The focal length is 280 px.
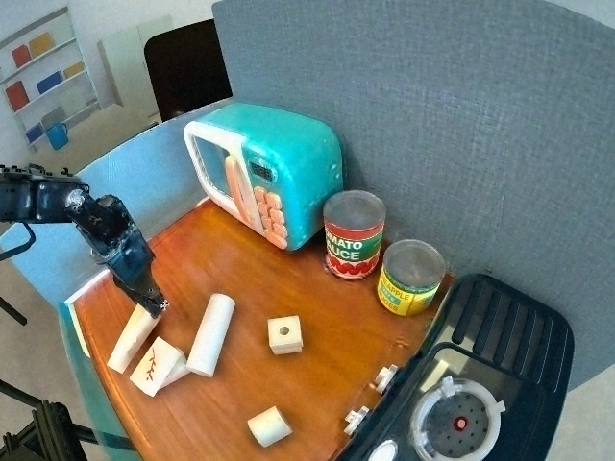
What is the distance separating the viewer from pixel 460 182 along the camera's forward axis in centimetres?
24.6

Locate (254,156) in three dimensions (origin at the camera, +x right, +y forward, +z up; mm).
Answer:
(-54, 275, 76)

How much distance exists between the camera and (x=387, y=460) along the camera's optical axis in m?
0.157

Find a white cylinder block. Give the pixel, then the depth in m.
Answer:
[214, 312], 0.282 m

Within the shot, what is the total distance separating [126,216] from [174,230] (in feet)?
0.706

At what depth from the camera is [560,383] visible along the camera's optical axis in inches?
6.43

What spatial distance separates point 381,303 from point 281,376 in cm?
13.8

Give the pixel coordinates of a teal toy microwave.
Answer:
[271,145]

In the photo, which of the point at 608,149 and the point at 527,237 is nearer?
the point at 608,149

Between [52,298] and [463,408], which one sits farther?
[52,298]

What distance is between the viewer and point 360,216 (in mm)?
307

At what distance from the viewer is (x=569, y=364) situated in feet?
0.567

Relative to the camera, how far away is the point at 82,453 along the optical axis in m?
0.197

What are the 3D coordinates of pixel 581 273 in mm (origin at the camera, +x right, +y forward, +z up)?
(272, 181, -42)

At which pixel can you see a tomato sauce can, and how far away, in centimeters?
[351, 227], 29.7 centimeters

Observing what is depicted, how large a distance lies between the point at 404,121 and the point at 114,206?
28.1cm

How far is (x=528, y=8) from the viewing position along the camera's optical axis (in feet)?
0.353

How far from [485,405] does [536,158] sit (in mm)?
212

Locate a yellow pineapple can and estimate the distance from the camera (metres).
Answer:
(401, 276), 0.272 metres

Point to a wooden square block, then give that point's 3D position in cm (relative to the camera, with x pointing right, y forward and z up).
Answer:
(294, 323), at (-1.3, 26.7, -9.1)

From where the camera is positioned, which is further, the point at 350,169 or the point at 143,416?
the point at 350,169

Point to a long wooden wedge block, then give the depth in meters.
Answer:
[123, 353], 0.248 meters

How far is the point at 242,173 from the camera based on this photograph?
326 millimetres
